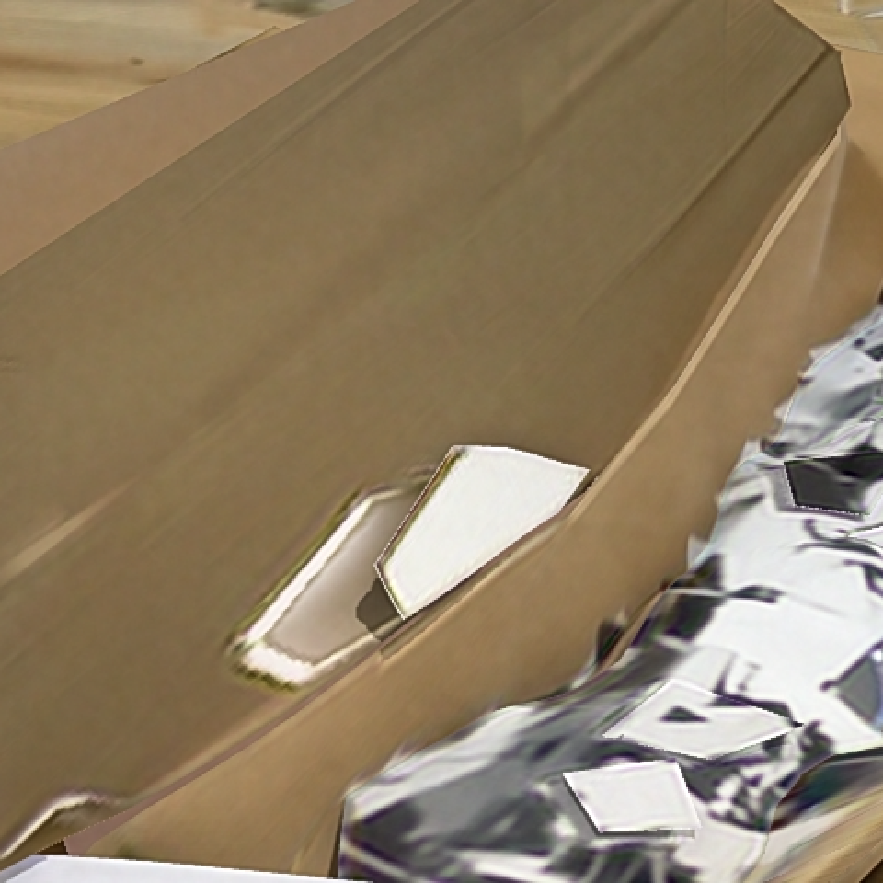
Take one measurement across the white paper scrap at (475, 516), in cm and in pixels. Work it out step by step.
True span ≈ 3.0 cm
Edges: (439, 465), (500, 551)
Span in pixels = √((500 - 439)² + (551 - 465)²) = 105 px
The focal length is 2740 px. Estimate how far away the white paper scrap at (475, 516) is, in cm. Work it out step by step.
Distance = focal length · true span / span in pixels = 2740 · 3.0 / 105 = 78.3 cm
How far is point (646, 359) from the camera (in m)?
0.83
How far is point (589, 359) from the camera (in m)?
0.82
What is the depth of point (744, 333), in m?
0.89
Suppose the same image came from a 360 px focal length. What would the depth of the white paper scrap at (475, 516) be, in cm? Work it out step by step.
Distance = focal length · true span / span in pixels = 360 · 3.0 / 105 = 10.3 cm
